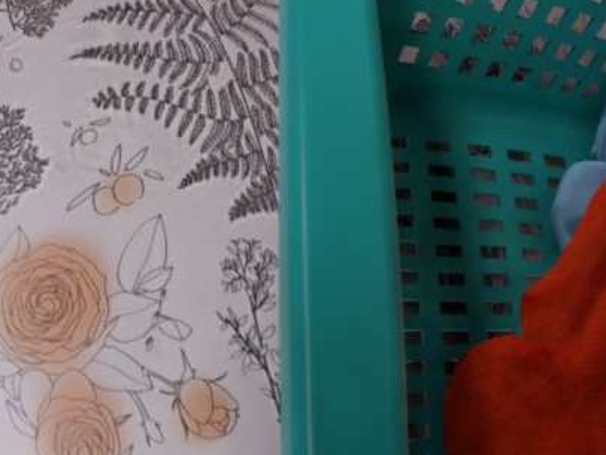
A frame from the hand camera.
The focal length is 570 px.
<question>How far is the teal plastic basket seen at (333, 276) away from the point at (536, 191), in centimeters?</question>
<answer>15.6</answer>
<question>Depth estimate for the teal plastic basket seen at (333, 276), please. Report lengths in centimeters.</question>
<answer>5.7</answer>
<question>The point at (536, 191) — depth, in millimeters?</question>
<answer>190</answer>
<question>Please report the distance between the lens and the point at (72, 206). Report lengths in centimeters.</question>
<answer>16.9</answer>
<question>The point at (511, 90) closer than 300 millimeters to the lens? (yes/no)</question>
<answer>yes</answer>
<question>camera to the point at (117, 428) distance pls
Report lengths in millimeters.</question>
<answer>149</answer>
